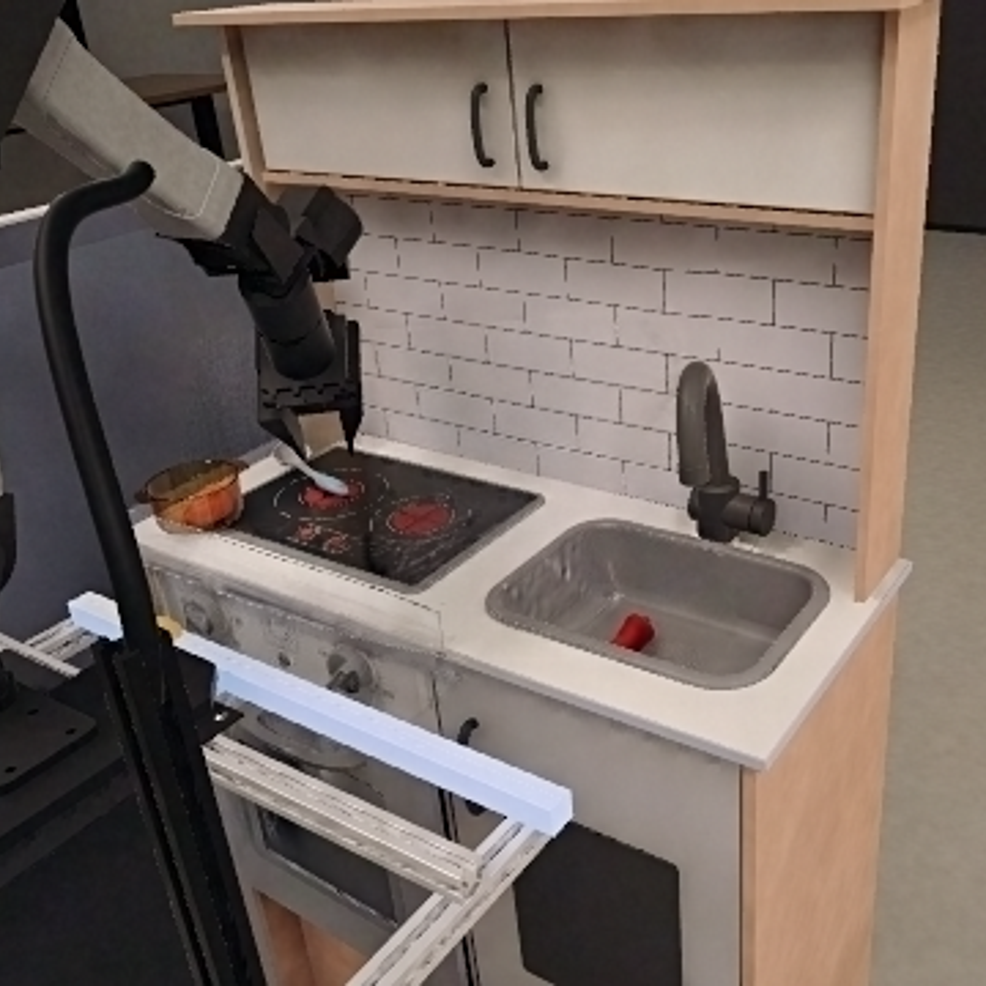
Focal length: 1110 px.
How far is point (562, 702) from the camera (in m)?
0.80
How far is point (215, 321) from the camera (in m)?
1.27
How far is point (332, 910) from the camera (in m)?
1.11
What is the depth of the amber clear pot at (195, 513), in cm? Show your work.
Actual size ~ 9.5 cm
Opposite edges: (132, 495), (241, 495)
Size in the image = 241 - 132 = 109 px
Distance = focal length * actual size / size in the image = 1110 * 9.5 / 109 = 96.7 cm
